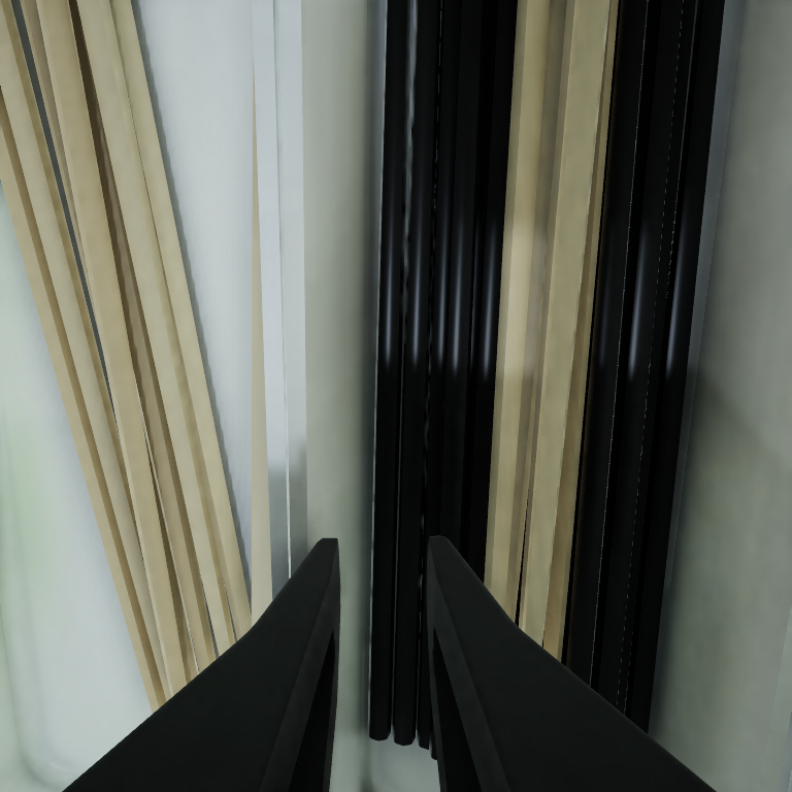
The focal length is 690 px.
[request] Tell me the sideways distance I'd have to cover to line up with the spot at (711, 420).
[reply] Right by 6.6 cm
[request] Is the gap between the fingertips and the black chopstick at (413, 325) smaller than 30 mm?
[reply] No
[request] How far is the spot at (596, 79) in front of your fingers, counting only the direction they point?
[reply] 4.1 cm
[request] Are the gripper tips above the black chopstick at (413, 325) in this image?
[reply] No
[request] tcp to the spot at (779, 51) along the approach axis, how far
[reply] 3.9 cm
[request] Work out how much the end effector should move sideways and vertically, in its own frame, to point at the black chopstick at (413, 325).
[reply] Right by 0.7 cm and up by 2.5 cm
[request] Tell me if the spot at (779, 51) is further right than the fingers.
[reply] Yes
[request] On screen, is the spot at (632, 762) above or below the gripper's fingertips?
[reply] Below
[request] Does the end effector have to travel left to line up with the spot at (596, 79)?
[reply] No
